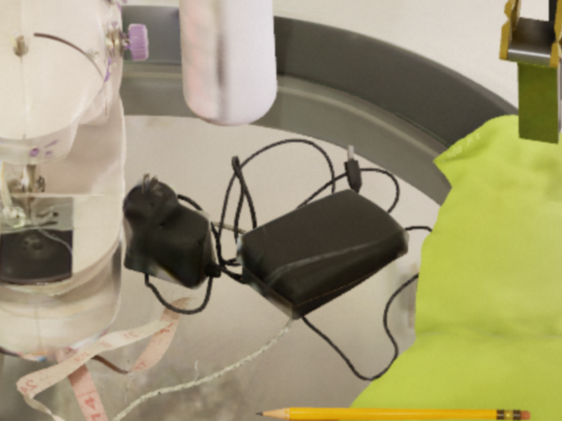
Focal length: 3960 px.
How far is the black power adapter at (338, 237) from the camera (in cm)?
224.8
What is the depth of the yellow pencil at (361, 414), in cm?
208.3
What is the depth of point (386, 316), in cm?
216.4
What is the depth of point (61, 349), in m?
2.14
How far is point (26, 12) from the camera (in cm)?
208.0
